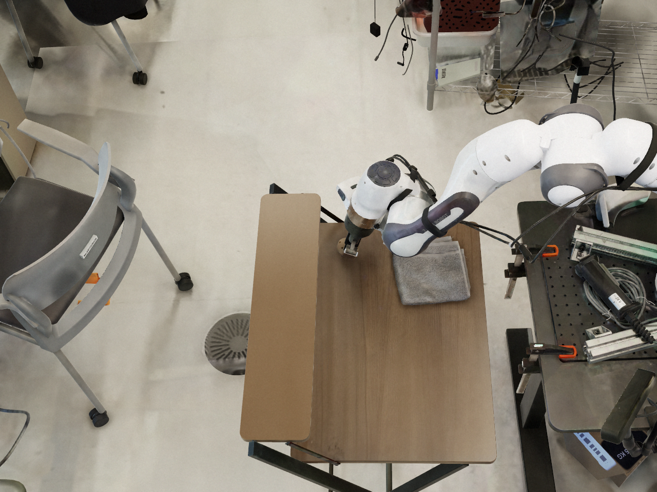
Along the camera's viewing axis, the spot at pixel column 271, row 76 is 3.5 m out.
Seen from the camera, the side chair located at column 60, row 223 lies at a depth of 2.6 m.
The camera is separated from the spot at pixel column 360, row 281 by 2.1 m.
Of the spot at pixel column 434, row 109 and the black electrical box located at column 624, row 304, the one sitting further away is the spot at pixel column 434, row 109.
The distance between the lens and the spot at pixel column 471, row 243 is 2.2 m.
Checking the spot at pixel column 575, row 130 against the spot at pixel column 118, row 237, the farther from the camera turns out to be the spot at pixel column 118, row 237.
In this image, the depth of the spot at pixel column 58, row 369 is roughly 2.8 m.
